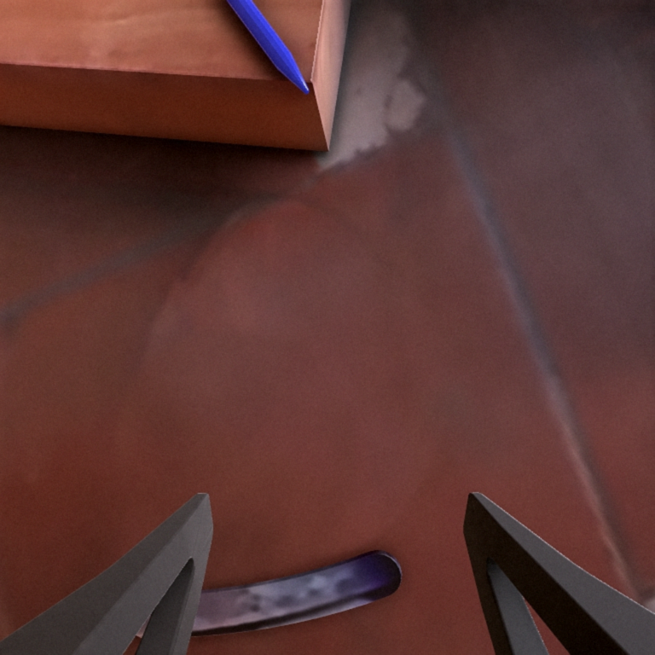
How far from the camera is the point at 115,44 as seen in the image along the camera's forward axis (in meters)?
0.140

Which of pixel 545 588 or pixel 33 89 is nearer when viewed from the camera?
pixel 545 588

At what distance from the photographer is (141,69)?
0.139 m

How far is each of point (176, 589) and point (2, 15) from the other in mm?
206

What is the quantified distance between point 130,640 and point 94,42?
0.182 metres

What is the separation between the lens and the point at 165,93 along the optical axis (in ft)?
0.494

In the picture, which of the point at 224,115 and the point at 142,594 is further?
the point at 224,115

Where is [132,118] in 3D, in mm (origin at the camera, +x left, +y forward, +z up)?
(89, 175, 96)

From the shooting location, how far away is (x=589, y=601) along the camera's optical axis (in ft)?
0.198

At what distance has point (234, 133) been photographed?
0.582 ft

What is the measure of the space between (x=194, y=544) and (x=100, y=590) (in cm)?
3.0

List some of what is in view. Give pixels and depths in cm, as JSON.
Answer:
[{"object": "long flat strip", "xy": [323, 585], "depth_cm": 18.1}, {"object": "blue pen", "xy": [255, 19], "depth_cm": 12.7}]

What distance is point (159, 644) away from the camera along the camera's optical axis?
0.265 feet

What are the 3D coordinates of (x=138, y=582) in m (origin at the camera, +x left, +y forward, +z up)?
(0.033, 0.066, -0.044)

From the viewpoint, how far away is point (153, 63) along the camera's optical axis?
0.138 meters

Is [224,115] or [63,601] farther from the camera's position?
[224,115]

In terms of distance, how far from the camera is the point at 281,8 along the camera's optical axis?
0.437 feet
